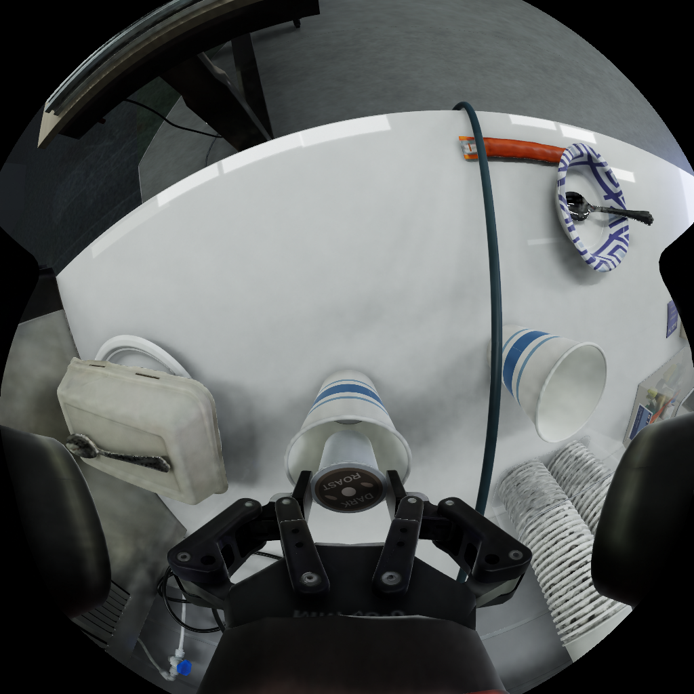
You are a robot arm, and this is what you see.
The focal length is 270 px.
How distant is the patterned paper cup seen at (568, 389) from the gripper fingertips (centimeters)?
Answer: My estimate: 22.1cm.
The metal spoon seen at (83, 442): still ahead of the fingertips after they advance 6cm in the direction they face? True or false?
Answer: false
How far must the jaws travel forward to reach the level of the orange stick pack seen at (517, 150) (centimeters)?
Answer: Around 2.3cm to go.
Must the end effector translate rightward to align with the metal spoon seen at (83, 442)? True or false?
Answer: false
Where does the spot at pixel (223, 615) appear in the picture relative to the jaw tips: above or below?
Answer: In the picture, the spot at pixel (223, 615) is below the jaw tips.
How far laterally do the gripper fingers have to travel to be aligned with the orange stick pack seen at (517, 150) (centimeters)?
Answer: For the orange stick pack seen at (517, 150): 17.7cm to the right.
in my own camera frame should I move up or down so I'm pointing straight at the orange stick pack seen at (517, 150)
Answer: It's up.
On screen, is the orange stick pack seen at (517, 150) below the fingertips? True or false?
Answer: False.
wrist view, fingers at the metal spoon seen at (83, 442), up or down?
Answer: Looks like down.
